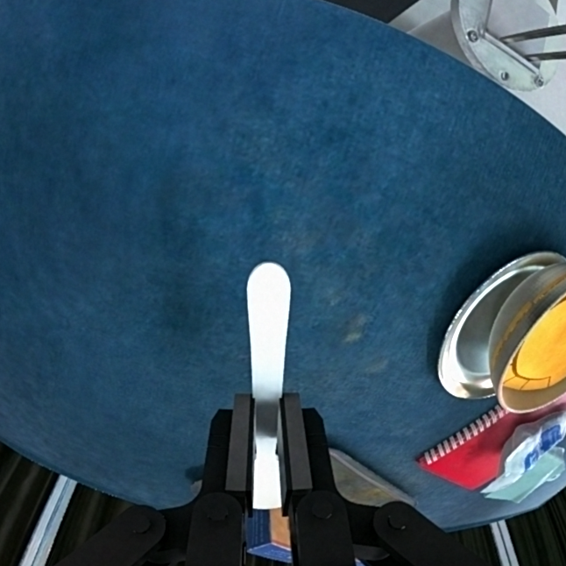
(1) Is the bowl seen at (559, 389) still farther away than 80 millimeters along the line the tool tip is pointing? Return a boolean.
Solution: false
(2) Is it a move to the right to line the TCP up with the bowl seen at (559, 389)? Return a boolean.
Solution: true
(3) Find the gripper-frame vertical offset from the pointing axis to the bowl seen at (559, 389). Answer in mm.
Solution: down by 75 millimeters
